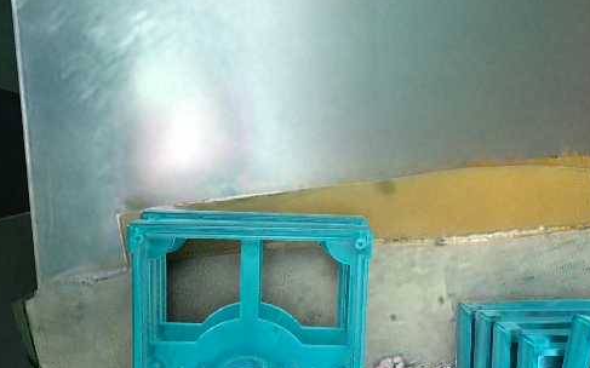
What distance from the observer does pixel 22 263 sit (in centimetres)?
100.8

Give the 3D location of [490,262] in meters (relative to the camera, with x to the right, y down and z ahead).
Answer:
(0.096, 0.039, 0.265)

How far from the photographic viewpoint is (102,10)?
10.70 inches

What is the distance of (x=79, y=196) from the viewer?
275mm

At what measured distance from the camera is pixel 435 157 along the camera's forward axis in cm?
28.9

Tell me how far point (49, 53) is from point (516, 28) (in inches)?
9.56

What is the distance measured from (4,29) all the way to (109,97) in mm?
874

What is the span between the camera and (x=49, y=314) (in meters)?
0.266

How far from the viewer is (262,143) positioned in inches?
11.07

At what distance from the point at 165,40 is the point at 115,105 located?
0.042 metres

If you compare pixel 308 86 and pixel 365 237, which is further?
pixel 308 86

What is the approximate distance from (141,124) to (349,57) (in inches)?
4.48

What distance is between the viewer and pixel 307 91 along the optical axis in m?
0.282

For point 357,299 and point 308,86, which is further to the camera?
point 308,86

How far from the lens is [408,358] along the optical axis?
0.876ft

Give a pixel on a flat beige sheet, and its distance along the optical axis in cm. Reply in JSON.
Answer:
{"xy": [395, 326], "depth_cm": 26.5}

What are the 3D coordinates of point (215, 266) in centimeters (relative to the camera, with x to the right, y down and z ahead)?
(-3.9, 4.1, 25.8)

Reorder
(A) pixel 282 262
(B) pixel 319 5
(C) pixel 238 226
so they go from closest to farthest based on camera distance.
(C) pixel 238 226 < (A) pixel 282 262 < (B) pixel 319 5
